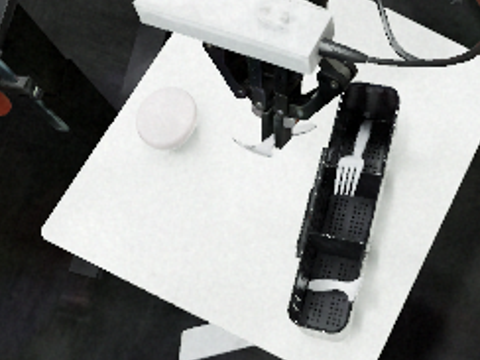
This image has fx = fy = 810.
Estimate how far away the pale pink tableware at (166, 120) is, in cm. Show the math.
True size ≈ 7.8 cm
Endpoints: (166, 86), (166, 151)
Apparent size = 151 - 86 = 65 px
Depth = focal length × true size / apparent size = 810 × 7.8 / 65 = 97.2 cm
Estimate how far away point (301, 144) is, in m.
0.95
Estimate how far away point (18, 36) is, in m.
1.17
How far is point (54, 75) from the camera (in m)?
1.29
